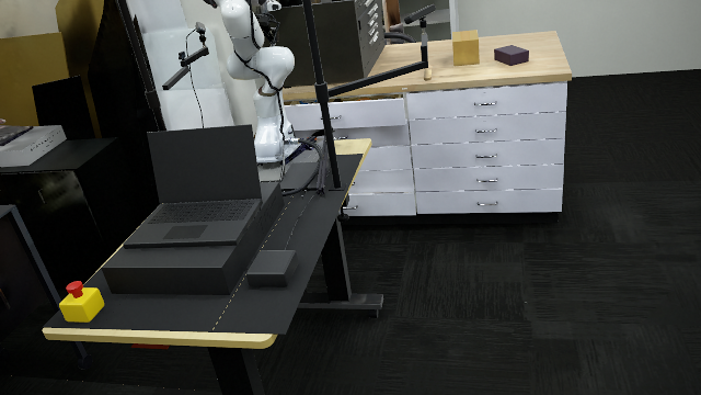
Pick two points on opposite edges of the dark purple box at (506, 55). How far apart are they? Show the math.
True span ~ 17.9 cm
Opposite edges: (494, 55), (529, 55)
Span in the image = 529 - 494 = 35 px
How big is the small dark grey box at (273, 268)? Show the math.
True span ~ 12.0 cm
Opposite edges: (249, 268), (295, 268)
Span in the image = 295 - 249 = 46 px
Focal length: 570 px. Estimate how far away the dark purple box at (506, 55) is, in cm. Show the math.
Distance = focal length * true span / span in the image = 570 * 17.9 / 35 = 291.5 cm
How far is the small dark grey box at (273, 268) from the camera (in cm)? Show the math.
Distance = focal length * true span / span in the image = 570 * 12.0 / 46 = 148.7 cm
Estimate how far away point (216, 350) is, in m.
1.480
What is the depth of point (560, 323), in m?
2.472
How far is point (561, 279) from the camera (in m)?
2.727
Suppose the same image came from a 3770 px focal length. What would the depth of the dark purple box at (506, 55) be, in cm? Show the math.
Distance = focal length * true span / span in the image = 3770 * 17.9 / 35 = 1928.1 cm
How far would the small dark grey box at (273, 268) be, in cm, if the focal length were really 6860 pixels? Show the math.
Distance = focal length * true span / span in the image = 6860 * 12.0 / 46 = 1789.6 cm
